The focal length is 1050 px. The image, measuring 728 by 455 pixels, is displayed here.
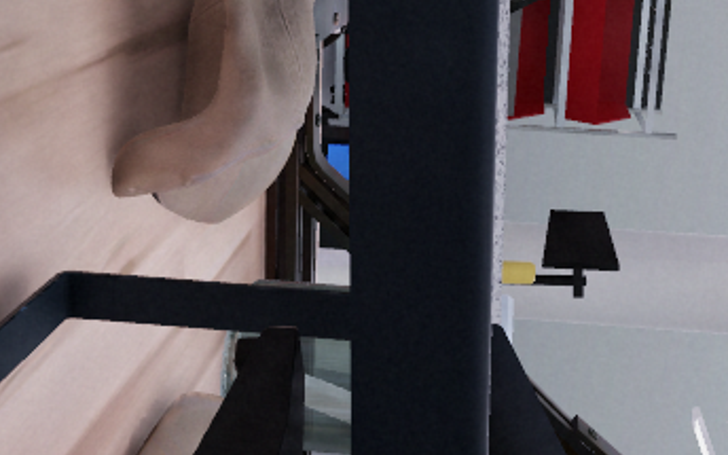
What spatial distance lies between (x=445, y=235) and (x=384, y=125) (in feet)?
0.03

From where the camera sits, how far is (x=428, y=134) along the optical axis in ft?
0.27

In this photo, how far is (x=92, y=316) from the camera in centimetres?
33.5

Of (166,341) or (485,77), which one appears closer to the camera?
(485,77)

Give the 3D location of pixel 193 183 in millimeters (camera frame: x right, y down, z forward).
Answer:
(-63, -17, 396)

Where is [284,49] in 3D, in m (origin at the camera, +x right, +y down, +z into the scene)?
(-0.030, -0.067, 0.393)

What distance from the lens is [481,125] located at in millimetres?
81

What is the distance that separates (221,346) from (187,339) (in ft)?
0.22

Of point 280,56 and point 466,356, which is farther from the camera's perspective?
point 280,56

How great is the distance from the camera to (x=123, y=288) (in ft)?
1.09

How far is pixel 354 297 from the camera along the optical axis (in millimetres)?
87

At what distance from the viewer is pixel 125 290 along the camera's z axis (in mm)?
331

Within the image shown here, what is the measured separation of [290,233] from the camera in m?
0.66

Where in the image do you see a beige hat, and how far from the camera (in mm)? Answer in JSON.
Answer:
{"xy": [246, 66], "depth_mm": 374}

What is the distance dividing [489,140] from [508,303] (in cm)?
51.2

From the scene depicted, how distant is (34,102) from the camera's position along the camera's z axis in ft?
1.07

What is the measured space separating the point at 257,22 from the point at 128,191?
8.0 cm
